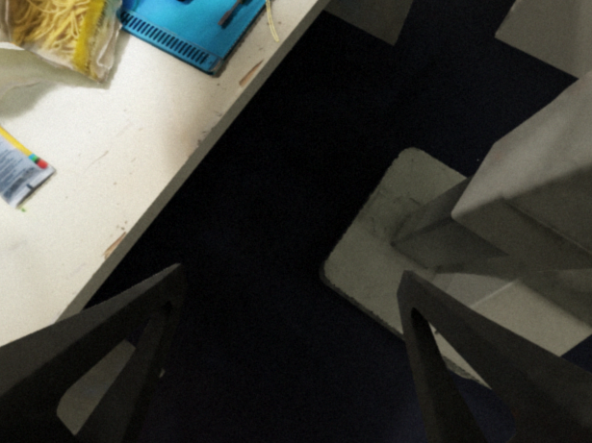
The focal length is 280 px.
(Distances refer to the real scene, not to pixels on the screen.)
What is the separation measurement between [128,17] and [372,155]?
94.5 centimetres

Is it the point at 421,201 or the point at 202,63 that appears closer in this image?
the point at 202,63

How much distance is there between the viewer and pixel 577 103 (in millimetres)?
309

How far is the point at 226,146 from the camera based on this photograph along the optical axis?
3.768 feet

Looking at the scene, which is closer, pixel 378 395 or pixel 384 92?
pixel 378 395

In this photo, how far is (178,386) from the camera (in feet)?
3.105

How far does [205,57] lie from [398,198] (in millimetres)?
667

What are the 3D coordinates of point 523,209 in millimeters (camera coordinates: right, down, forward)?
(260, -14, 324)

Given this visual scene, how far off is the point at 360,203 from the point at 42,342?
1.082 meters

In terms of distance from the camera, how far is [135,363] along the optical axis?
94 mm

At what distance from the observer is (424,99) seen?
1198 mm

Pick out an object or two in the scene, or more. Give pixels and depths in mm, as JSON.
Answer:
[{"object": "blue silicone repair mat", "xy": [173, 28], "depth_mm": 351}]

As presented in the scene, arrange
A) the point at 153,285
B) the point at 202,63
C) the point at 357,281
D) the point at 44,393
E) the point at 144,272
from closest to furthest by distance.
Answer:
the point at 44,393 < the point at 153,285 < the point at 202,63 < the point at 357,281 < the point at 144,272

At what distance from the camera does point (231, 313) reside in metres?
1.000

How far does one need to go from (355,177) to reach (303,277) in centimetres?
44.4

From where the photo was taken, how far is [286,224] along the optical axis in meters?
1.075

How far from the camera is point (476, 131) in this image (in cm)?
116.4

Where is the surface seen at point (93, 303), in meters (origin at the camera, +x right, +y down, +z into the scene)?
(-0.734, 0.297, 1.008)
